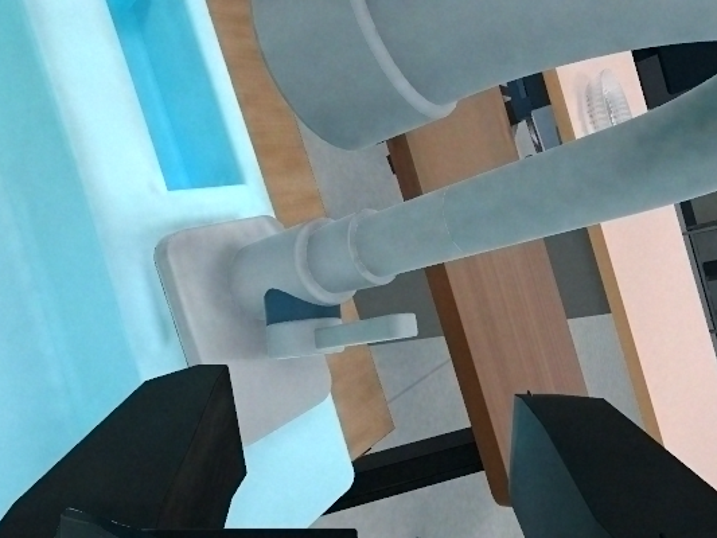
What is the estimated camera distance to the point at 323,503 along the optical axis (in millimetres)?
201

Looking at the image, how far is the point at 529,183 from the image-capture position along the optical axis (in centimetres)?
10.8

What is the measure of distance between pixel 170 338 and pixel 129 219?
0.133 feet

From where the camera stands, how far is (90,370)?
18.2cm

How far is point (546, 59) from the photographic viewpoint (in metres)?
0.041

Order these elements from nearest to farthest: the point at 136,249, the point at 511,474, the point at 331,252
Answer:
the point at 511,474 → the point at 331,252 → the point at 136,249

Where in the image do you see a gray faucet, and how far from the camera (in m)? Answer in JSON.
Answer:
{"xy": [416, 78], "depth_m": 0.043}

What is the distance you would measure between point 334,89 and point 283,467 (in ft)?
0.571

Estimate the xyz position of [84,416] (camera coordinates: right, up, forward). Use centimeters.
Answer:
(-10.0, -5.4, 19.2)

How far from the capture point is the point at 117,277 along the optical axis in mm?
163

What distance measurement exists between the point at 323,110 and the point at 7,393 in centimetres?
19.3

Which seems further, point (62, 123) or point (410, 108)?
point (62, 123)

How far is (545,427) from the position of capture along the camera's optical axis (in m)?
0.074

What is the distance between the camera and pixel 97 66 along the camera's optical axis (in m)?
0.172

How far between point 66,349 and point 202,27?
0.436ft

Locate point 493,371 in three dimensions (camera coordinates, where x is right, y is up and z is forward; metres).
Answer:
(0.077, -0.059, 0.287)

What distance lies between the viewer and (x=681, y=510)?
5.7cm

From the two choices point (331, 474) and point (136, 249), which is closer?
point (136, 249)
